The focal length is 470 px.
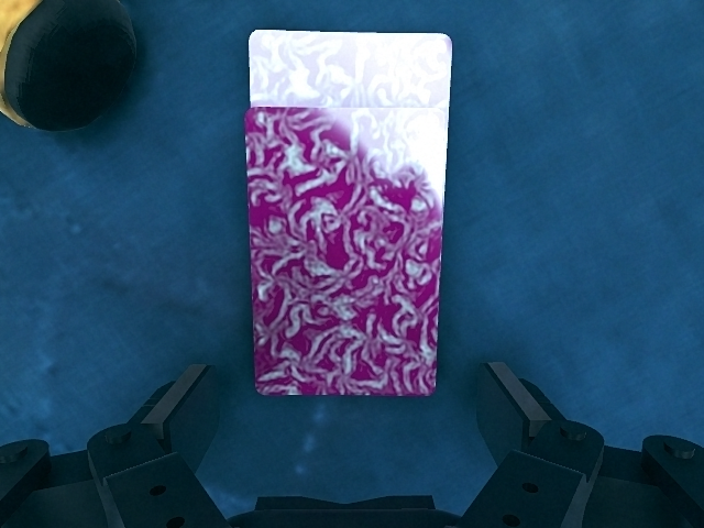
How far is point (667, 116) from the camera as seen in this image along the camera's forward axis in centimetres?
13.7

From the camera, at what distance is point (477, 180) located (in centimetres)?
14.0

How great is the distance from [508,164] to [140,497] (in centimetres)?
12.3

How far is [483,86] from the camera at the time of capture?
0.443 feet

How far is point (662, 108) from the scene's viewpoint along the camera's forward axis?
0.447ft

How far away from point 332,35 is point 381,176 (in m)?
0.041

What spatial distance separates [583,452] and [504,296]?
61 mm

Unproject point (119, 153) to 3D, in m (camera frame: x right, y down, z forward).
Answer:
(-0.069, -0.033, 0.138)

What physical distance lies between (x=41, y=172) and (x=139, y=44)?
0.158ft

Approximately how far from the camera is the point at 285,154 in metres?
0.135

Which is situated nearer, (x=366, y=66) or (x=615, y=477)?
(x=615, y=477)

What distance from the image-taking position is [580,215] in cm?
14.2

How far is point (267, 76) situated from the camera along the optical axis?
0.132 meters

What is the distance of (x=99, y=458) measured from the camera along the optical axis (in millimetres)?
92

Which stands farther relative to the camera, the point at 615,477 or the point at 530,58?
the point at 530,58

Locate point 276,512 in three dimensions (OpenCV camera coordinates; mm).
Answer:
(-13, 42, 78)

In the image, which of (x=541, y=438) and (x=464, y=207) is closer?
(x=541, y=438)
